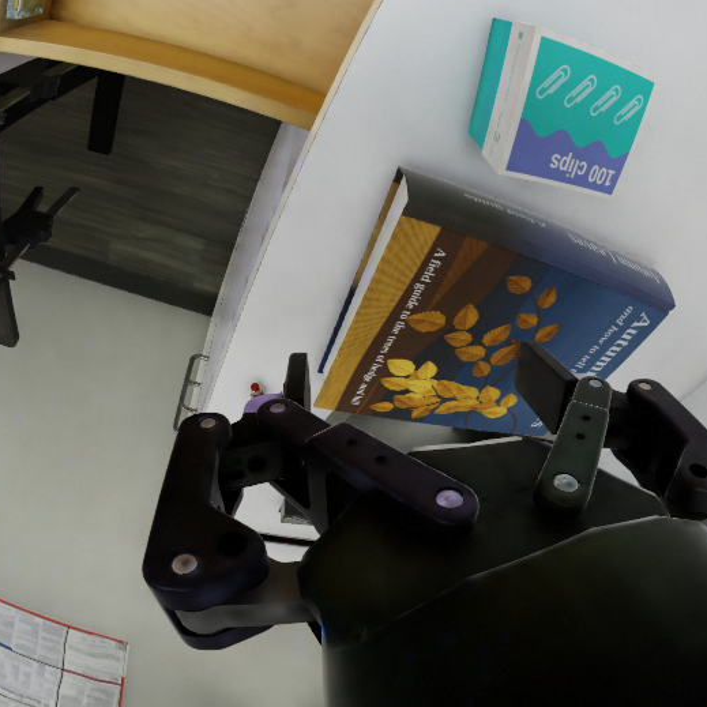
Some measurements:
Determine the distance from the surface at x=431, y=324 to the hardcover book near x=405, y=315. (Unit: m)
0.020 m
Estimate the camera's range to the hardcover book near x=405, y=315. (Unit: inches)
10.3 in
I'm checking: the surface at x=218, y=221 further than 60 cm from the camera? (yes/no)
Yes
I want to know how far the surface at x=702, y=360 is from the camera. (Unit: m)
0.400 m
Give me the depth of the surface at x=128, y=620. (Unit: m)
0.703 m
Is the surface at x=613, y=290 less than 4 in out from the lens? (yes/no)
No
